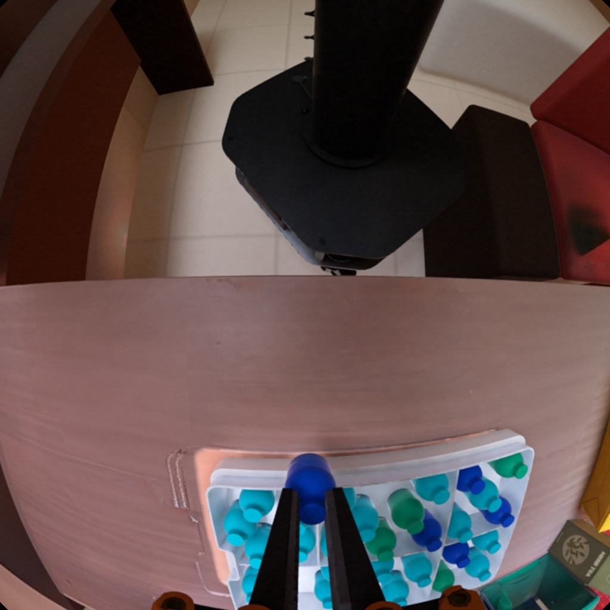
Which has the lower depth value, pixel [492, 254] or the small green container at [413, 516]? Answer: The small green container at [413, 516] is in front.
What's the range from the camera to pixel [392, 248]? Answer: It's 54.1cm away.
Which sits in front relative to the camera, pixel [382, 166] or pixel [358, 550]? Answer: Pixel [358, 550].
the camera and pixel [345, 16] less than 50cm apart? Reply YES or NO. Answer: YES
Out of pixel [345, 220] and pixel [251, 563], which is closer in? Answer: Pixel [251, 563] is the nearer one.
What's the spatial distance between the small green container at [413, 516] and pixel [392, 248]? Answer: About 46.9cm, straight-line.
